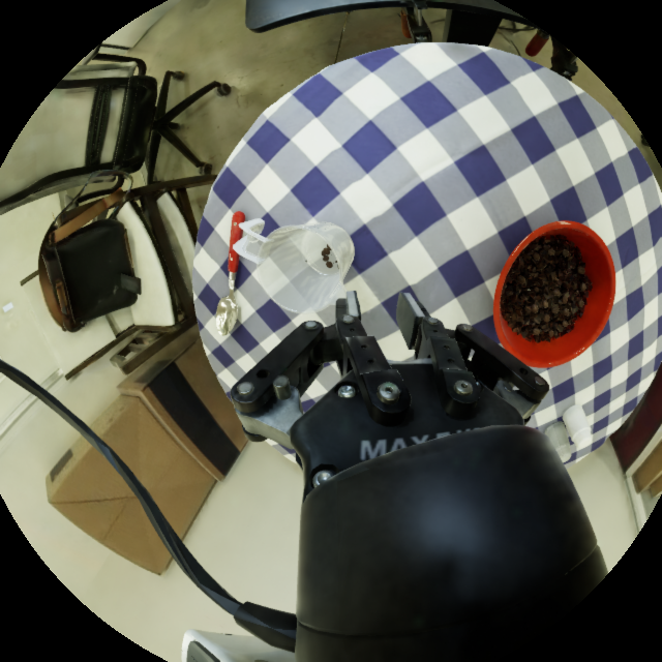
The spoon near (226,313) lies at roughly 378 mm from the camera.
